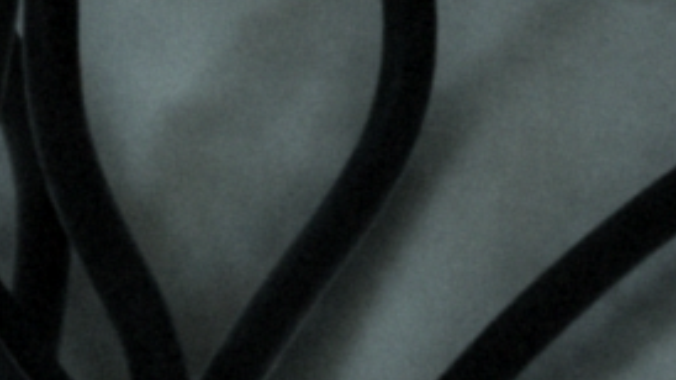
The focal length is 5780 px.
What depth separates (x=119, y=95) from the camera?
61.5 cm

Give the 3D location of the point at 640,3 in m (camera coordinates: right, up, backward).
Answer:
(0.033, 0.020, -0.629)

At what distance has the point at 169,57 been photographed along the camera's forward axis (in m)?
0.620

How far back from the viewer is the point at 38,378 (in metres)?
0.496

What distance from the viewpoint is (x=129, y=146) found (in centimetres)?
60.7

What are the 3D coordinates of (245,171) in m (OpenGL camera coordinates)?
(-0.010, 0.002, -0.604)

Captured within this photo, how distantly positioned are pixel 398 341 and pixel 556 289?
1.9 cm

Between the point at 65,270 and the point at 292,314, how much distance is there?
23 millimetres

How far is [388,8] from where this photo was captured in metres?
0.605

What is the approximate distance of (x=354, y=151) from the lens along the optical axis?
59.8cm

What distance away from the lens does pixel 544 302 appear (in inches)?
22.47

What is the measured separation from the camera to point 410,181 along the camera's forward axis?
60.3 cm

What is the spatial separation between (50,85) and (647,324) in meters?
0.065

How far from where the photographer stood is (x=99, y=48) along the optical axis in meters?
0.621

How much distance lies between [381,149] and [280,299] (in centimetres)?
3.0

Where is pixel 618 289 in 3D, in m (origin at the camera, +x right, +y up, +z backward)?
(0.029, -0.010, -0.590)

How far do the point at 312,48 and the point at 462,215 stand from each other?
33mm
